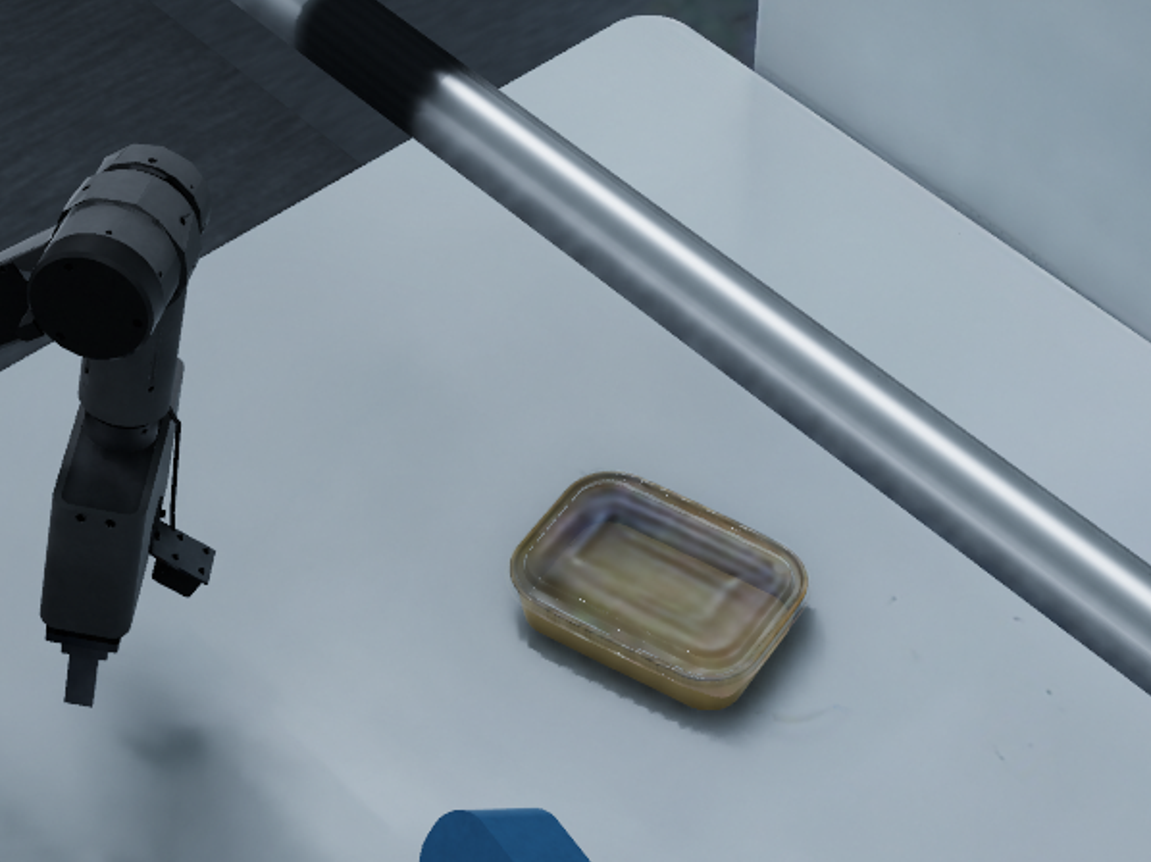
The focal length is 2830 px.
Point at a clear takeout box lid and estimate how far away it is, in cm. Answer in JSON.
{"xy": [653, 576], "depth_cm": 167.1}
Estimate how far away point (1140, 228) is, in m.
1.834
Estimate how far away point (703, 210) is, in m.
1.949
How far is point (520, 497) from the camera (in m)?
1.767
